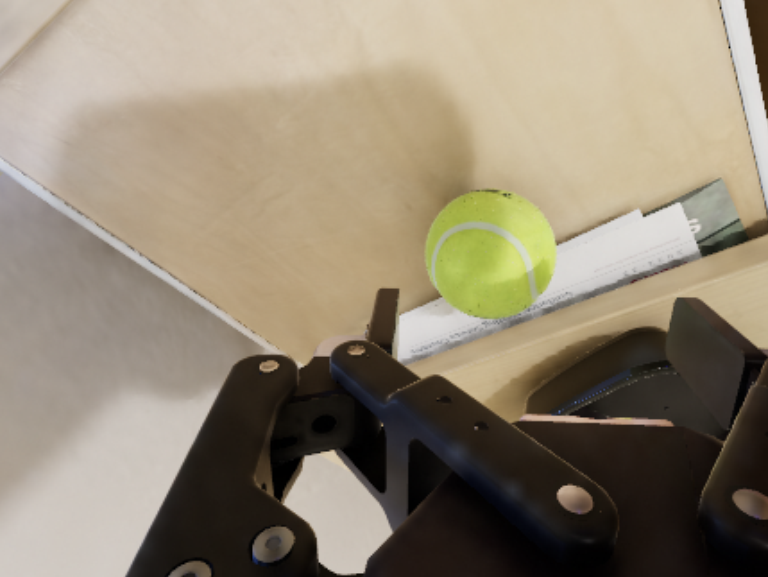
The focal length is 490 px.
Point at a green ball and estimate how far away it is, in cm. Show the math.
Position in the image: (482, 251)
Opposite edges: (432, 282), (549, 224)
Size in the image = sqrt((549 - 432)^2 + (282 - 224)^2) = 131 px
Physical size: about 6.4 cm
Depth = focal length * physical size / size in the image = 490 * 6.4 / 131 = 23.9 cm
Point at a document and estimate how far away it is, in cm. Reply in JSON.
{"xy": [722, 228], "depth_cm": 28.2}
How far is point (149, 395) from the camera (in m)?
0.391
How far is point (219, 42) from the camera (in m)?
0.214
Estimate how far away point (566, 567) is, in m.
0.065
